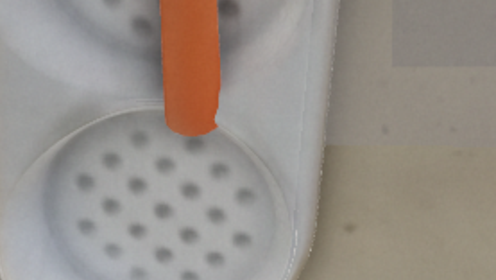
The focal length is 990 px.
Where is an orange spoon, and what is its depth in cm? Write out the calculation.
Pixel: (196, 87)
Opposite edges: (159, 5), (216, 2)
Size in pixels = √((216 - 159)² + (5 - 2)²) = 57 px
True size ≈ 1.6 cm
Depth = focal length · true size / size in pixels = 990 · 1.6 / 57 = 27.8 cm
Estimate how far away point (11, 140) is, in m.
0.283
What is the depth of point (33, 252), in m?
0.319
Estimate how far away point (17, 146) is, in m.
0.285
